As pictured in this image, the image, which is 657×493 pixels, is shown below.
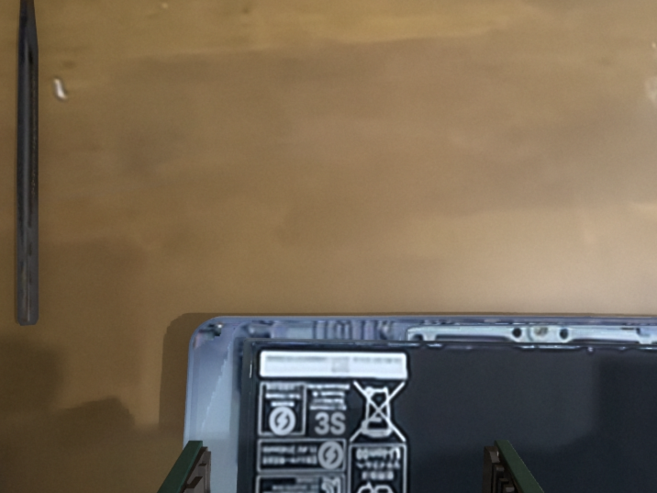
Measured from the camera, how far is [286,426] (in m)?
0.18

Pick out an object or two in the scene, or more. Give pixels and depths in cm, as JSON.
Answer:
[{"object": "long thin dark rod", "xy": [27, 116], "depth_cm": 20.0}]

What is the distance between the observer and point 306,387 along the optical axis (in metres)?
0.19

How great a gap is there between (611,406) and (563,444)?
2.5 centimetres

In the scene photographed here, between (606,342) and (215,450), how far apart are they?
0.16m

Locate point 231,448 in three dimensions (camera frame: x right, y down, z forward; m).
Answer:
(-0.035, 0.074, 0.187)

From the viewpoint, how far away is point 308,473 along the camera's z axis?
183 mm

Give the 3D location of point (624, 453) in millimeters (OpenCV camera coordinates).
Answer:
(116, 81, 197)

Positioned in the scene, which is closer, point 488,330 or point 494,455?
point 494,455

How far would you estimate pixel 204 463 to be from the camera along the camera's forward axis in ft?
0.47

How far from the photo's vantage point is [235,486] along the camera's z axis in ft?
0.61

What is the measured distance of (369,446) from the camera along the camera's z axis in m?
0.19

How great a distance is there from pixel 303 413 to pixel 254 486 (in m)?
0.03

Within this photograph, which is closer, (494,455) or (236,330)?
(494,455)

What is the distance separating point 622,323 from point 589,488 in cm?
6.6

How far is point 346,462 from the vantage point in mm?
185

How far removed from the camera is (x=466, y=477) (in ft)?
0.62
